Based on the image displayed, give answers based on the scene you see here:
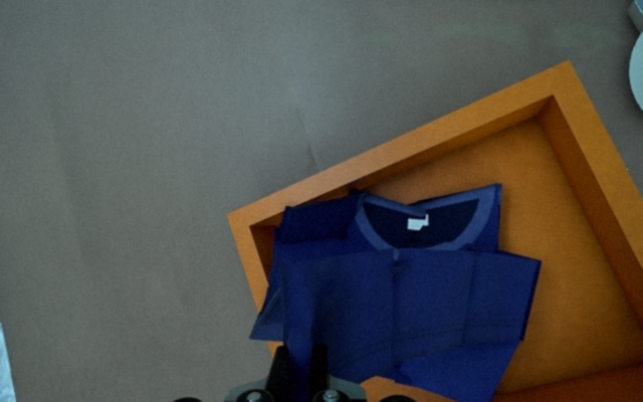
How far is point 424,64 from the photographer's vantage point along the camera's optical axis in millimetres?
418

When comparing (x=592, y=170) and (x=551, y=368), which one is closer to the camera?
(x=592, y=170)

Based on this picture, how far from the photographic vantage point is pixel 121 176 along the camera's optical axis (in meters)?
0.55

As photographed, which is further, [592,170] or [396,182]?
[396,182]

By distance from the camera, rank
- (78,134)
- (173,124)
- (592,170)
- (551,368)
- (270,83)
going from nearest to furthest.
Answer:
1. (592,170)
2. (551,368)
3. (270,83)
4. (173,124)
5. (78,134)

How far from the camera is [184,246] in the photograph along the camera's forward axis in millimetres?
511

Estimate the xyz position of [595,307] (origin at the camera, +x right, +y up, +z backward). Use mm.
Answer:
(261, -101, -350)

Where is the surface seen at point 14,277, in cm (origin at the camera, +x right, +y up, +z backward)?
(-51.6, -12.9, -61.8)

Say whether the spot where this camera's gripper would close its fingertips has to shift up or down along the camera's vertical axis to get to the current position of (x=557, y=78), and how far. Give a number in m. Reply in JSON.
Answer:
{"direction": "up", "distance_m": 0.175}

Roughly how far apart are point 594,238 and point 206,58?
511 millimetres

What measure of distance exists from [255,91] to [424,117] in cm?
22.2

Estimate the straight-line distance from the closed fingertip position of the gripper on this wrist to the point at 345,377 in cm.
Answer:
4.4

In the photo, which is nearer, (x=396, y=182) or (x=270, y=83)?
(x=396, y=182)

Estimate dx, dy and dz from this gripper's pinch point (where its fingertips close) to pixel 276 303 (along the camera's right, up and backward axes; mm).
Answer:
(-17, 13, -52)

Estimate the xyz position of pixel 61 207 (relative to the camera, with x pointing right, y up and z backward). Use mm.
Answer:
(-418, -10, -591)

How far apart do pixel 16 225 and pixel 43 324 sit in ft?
0.57

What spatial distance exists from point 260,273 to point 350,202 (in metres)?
0.12

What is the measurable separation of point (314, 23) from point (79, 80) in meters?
0.40

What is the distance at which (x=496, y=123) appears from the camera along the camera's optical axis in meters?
0.34

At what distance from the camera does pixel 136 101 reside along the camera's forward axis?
55.2 centimetres

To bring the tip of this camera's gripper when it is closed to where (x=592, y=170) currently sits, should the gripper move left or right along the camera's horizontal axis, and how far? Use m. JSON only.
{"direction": "right", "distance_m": 0.229}

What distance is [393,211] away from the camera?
396mm

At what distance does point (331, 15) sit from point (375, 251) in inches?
14.18

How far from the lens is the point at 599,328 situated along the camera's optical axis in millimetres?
348

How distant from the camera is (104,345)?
0.55m

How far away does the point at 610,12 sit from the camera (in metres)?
0.36

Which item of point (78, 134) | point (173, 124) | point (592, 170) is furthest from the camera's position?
point (78, 134)
